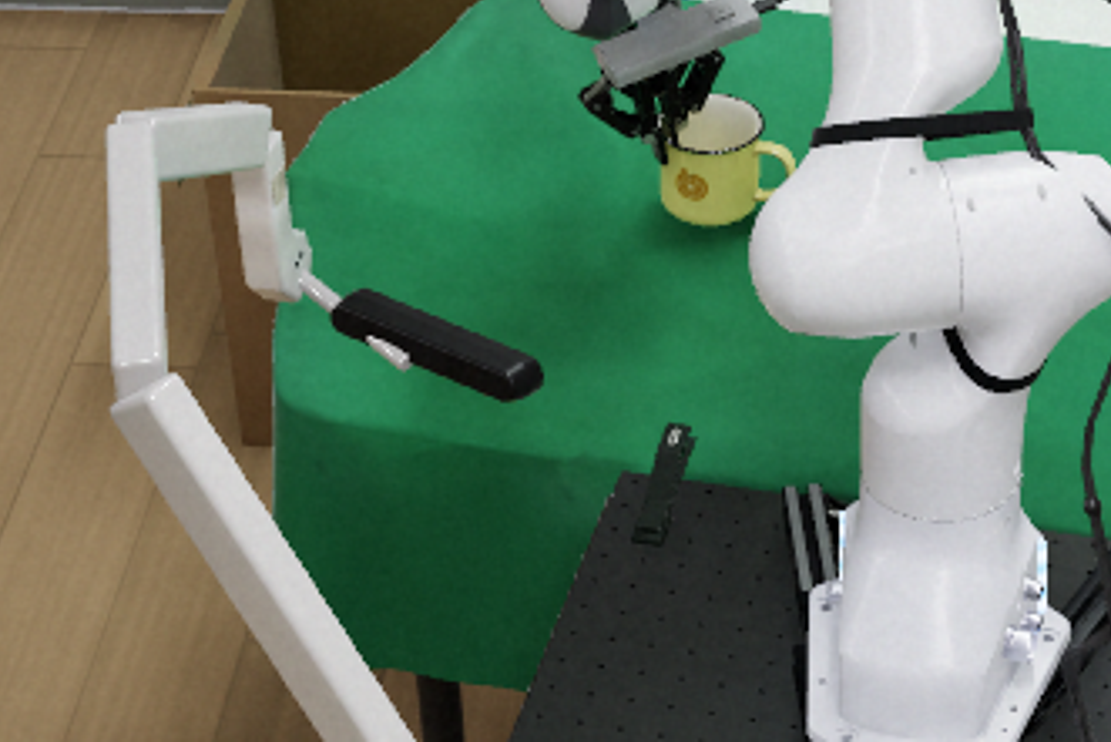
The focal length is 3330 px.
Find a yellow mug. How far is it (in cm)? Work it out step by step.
Pixel: (719, 166)
Endpoints: (666, 207), (764, 125)
Size in pixels = sqrt((764 - 666)**2 + (207 - 125)**2) = 128 px
Physical size ~ 11.4 cm
Depth = focal length * physical size / size in pixels = 3330 * 11.4 / 128 = 296.6 cm
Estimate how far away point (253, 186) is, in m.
2.400
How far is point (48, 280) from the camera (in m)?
4.182
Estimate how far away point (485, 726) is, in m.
3.478
